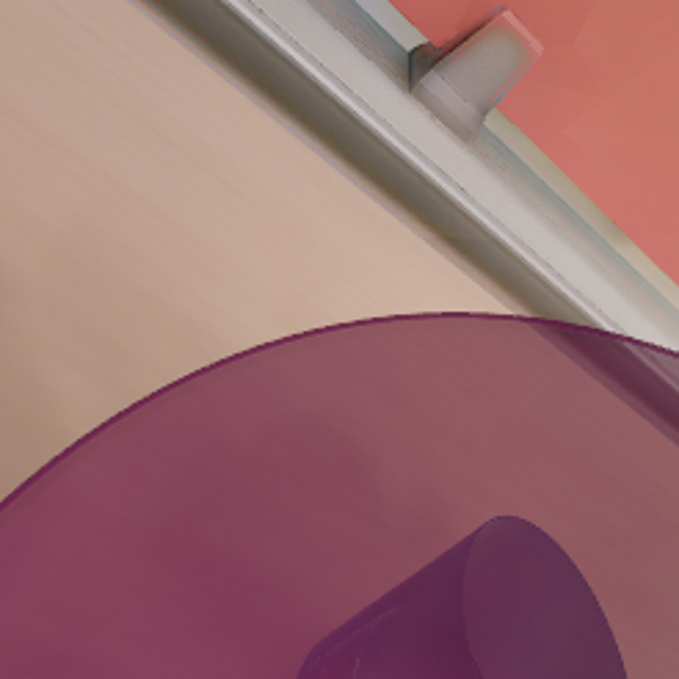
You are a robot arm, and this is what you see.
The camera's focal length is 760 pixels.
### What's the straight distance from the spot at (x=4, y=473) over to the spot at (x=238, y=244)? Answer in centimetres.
15.3

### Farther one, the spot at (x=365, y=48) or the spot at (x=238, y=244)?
spot at (x=365, y=48)

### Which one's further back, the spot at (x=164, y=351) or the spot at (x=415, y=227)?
spot at (x=415, y=227)

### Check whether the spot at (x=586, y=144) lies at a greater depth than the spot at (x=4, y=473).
Yes.

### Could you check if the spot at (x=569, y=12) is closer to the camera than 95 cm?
Yes.

